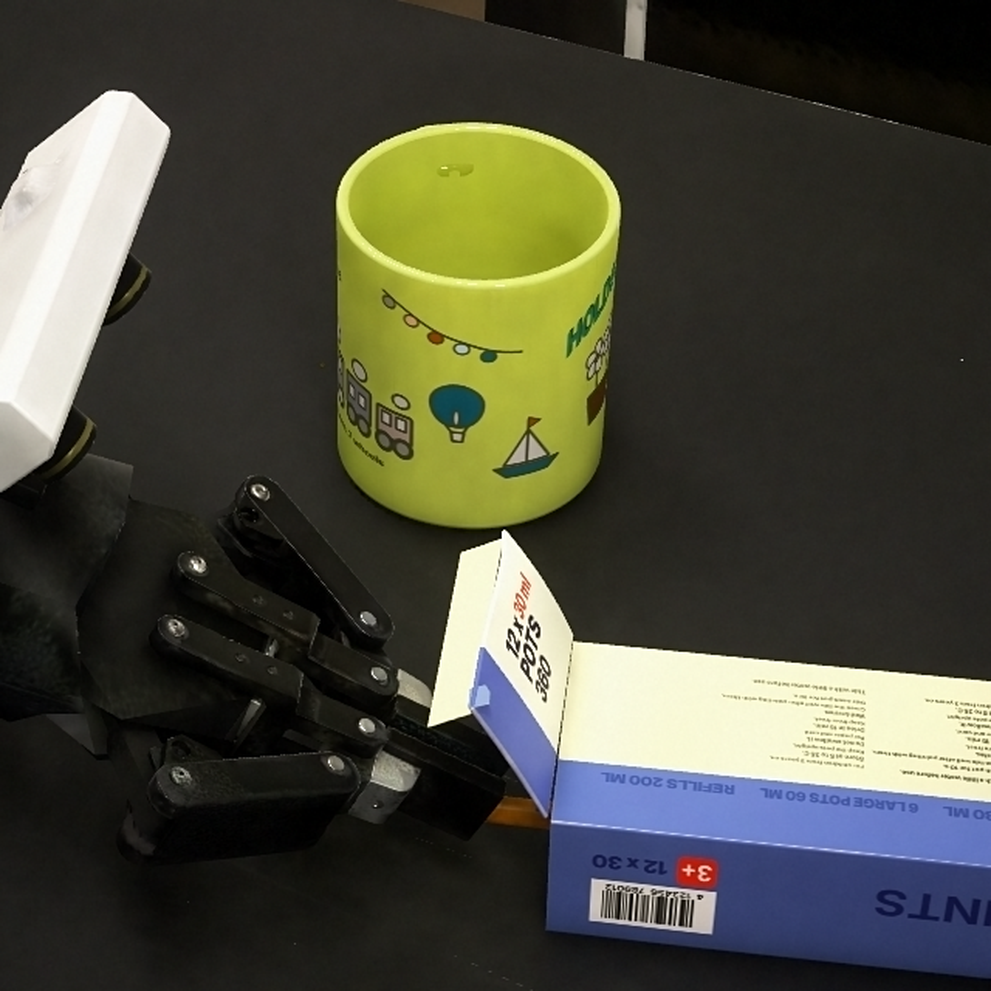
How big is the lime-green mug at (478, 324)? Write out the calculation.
True span ≈ 12.6 cm
Endpoints: (478, 122), (478, 529)
Span in pixels = 529 − 122 = 407 px
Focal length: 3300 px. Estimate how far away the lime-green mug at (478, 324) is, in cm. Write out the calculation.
Depth = focal length × true span / span in pixels = 3300 × 12.6 / 407 = 102.2 cm
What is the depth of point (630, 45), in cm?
191.8
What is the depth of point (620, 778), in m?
0.88
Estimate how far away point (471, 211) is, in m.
1.04
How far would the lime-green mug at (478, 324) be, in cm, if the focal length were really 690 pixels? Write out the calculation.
Depth = focal length × true span / span in pixels = 690 × 12.6 / 407 = 21.4 cm
